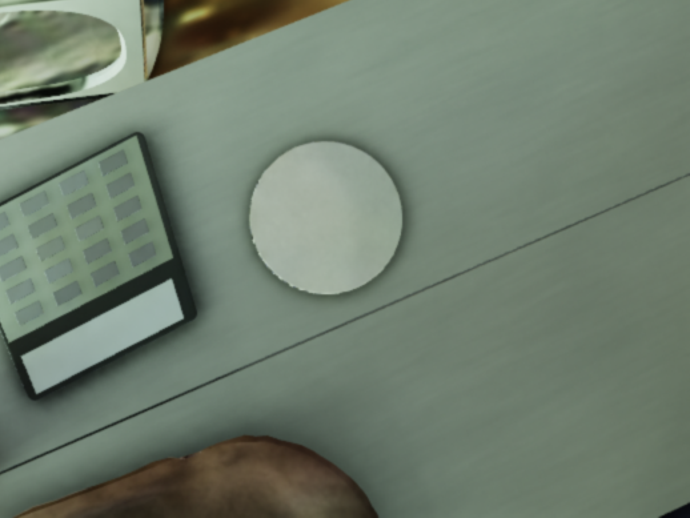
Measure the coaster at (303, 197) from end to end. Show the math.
True span ≈ 11.6 cm
Edge pixels: (271, 271), (379, 163)
Span in pixels = √((379 - 271)² + (271 - 163)²) = 153 px
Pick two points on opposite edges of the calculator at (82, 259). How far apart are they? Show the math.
True span ≈ 14.2 cm
Edge pixels: (43, 180), (129, 352)
Span in pixels = √((129 - 43)² + (352 - 180)²) = 192 px
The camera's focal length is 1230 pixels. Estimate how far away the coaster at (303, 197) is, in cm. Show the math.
Distance = focal length × true span / span in pixels = 1230 × 11.6 / 153 = 93.3 cm
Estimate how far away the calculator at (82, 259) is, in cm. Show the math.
Distance = focal length × true span / span in pixels = 1230 × 14.2 / 192 = 91.0 cm
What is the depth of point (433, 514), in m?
0.917
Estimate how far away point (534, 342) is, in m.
0.938
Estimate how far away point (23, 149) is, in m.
0.920
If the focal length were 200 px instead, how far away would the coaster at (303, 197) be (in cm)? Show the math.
Distance = focal length × true span / span in pixels = 200 × 11.6 / 153 = 15.2 cm
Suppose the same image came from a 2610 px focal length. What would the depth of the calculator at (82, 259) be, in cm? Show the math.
Distance = focal length × true span / span in pixels = 2610 × 14.2 / 192 = 193.0 cm
